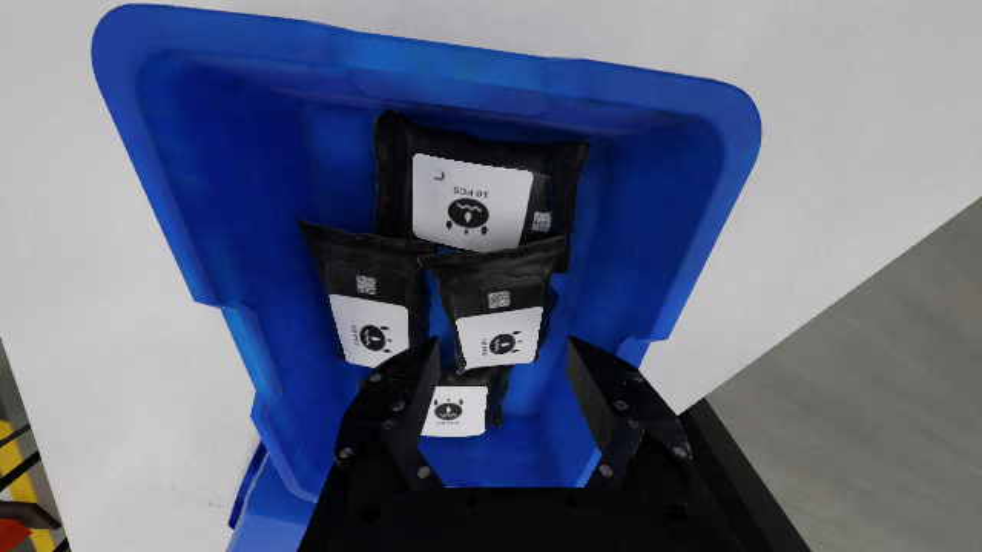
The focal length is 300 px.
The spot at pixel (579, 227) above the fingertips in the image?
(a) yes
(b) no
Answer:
(a) yes
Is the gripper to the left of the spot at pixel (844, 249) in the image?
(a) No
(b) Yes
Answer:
(b) Yes
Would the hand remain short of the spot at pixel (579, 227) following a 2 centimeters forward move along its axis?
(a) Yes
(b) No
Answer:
(a) Yes
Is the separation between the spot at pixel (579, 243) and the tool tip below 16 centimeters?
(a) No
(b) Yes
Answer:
(b) Yes
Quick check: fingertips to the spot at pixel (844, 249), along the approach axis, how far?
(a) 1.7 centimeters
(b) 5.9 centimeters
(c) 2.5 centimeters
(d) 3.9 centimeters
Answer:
(d) 3.9 centimeters
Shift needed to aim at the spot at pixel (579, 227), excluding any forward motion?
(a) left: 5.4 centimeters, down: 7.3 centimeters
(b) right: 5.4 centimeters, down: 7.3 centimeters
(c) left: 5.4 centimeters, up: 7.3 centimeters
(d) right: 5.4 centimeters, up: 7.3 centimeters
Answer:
(d) right: 5.4 centimeters, up: 7.3 centimeters
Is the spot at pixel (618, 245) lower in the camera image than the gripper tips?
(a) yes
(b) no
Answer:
(b) no
